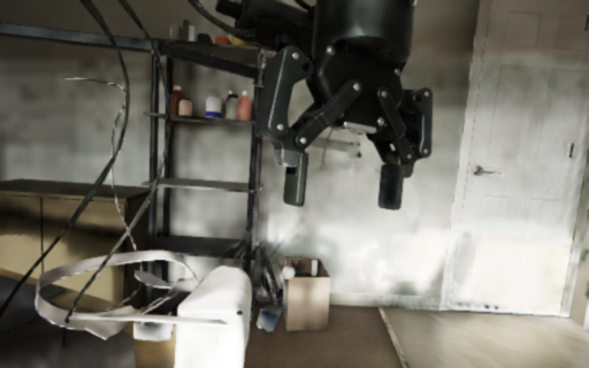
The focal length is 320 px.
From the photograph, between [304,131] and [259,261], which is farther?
[259,261]

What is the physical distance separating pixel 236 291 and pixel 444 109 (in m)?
1.965

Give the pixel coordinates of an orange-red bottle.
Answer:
(246, 104)

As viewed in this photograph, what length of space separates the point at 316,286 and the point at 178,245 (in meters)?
0.807

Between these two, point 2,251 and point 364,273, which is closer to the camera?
point 2,251

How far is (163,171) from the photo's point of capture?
1.968m

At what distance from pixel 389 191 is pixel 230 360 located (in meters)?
0.236

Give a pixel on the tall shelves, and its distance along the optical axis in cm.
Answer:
[177, 245], 180.6 cm

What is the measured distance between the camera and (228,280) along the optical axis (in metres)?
0.414

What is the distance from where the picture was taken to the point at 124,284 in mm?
1621

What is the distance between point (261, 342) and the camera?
5.386 ft

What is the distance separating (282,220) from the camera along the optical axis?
6.647 ft

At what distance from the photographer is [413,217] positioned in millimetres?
2050

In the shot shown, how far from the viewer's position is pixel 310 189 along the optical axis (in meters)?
2.008

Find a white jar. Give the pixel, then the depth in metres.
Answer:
(213, 101), 1.640 metres

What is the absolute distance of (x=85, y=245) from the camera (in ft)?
5.191

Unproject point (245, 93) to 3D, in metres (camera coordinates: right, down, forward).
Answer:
(-0.258, -0.477, 1.693)

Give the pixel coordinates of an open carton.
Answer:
[314, 309]

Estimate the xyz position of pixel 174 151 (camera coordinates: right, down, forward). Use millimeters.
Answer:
(-733, -200, 1955)

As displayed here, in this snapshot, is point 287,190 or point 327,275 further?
point 327,275

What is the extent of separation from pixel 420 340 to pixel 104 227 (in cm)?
175.6
